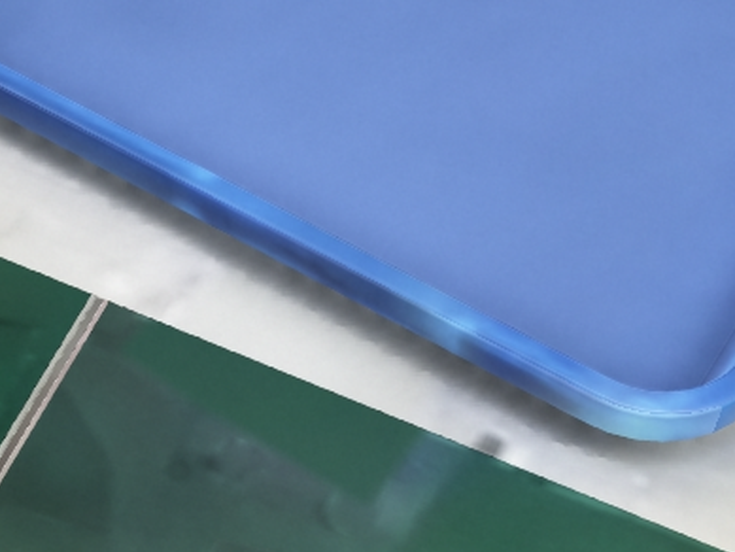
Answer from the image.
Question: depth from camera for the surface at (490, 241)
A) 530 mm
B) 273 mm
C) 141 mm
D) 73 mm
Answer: A

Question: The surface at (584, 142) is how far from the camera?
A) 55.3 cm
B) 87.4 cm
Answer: A

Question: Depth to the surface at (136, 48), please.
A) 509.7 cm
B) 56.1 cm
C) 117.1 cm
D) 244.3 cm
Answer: B

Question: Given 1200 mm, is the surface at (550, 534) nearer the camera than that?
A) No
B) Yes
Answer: B

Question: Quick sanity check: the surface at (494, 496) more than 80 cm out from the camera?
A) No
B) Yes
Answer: A

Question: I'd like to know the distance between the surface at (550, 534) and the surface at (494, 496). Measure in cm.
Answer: 1.7 cm

